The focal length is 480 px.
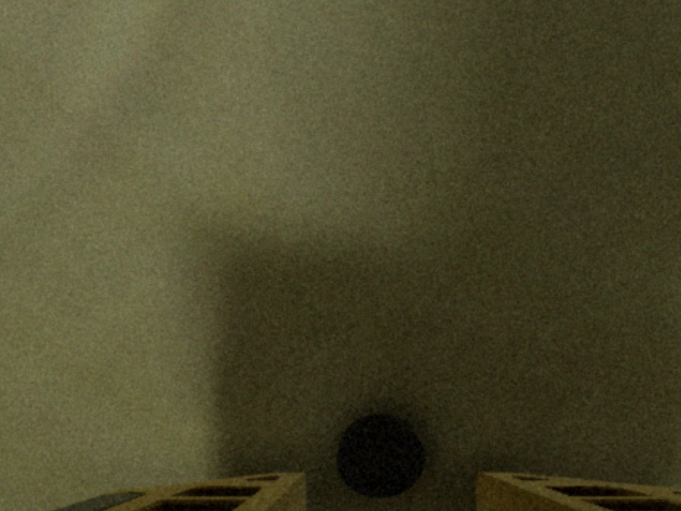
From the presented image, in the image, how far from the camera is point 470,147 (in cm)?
9.1

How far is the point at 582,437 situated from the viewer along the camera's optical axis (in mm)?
111

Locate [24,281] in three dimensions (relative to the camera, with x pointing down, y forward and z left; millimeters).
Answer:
(5, 100, 64)

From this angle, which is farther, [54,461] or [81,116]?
[54,461]

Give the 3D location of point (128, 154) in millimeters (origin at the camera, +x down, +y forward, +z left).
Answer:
(-20, 92, 41)

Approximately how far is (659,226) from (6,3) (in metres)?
0.132

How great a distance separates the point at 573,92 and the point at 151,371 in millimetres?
102

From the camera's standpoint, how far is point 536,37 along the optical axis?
8.5 centimetres

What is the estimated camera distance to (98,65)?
86 millimetres

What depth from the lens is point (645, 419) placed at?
0.110 m

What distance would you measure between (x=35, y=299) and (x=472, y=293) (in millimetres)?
90

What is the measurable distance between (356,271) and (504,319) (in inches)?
1.30

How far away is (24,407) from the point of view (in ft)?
0.356

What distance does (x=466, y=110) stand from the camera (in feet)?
0.292

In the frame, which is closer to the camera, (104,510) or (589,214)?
(104,510)

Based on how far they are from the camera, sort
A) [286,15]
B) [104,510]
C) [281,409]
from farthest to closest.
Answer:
[281,409] → [286,15] → [104,510]

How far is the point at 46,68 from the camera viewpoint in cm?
8.7
